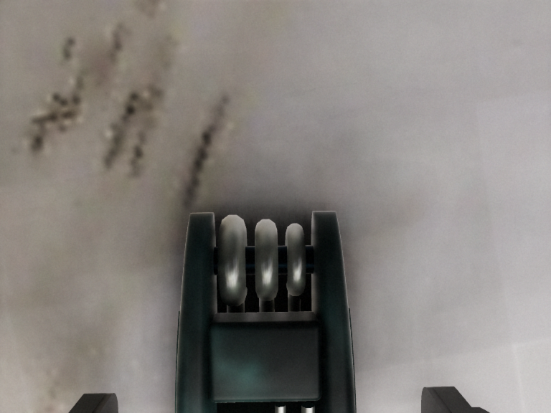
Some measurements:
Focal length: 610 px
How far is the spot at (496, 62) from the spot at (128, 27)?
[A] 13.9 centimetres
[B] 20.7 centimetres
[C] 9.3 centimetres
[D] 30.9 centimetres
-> [C]
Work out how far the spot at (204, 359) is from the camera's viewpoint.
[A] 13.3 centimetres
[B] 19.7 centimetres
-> [A]
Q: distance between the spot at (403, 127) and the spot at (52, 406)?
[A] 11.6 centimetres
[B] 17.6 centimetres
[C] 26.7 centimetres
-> [A]
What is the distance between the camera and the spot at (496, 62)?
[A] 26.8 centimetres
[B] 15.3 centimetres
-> [B]
